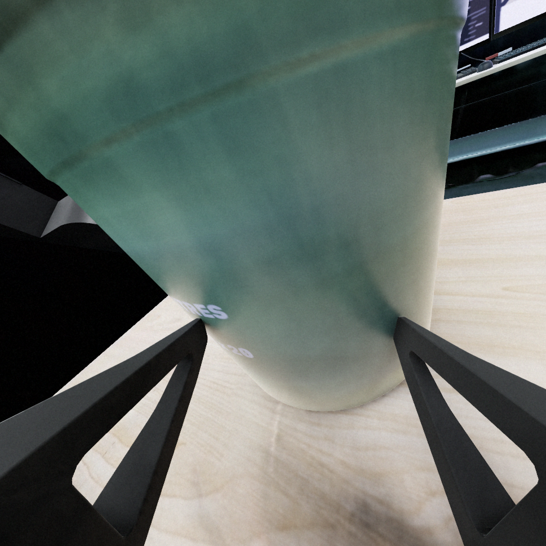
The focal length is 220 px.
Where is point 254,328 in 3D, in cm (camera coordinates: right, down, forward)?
(-0.5, 2.1, 9.6)

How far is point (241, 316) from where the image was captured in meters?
0.092

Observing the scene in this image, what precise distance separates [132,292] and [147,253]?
1400 mm

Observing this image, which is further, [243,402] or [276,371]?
[243,402]

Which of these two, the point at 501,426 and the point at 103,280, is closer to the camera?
the point at 501,426

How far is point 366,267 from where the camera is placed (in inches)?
2.98

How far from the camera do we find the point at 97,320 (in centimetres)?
121.6

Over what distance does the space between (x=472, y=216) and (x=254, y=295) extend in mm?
287

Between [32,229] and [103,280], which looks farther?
[103,280]

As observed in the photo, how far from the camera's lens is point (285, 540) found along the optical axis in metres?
0.116

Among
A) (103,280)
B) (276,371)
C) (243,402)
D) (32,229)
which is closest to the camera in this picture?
(276,371)

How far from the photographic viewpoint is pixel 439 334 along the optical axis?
0.483 ft

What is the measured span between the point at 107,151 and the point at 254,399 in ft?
0.571

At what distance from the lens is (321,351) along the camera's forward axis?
3.99 inches

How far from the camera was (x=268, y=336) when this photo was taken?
0.321 feet

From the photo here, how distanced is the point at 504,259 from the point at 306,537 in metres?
0.230

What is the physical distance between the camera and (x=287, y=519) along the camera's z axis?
0.395 ft

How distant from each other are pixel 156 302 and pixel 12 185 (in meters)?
1.084

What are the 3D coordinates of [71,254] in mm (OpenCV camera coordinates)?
(-887, -102, 1131)

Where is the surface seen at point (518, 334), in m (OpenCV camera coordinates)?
(0.155, 0.038, 0.125)

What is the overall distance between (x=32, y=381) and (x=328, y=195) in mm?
1409

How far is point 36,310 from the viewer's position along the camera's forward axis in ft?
3.446

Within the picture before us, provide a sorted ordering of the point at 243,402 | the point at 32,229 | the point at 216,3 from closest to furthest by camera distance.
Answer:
the point at 216,3 < the point at 243,402 < the point at 32,229
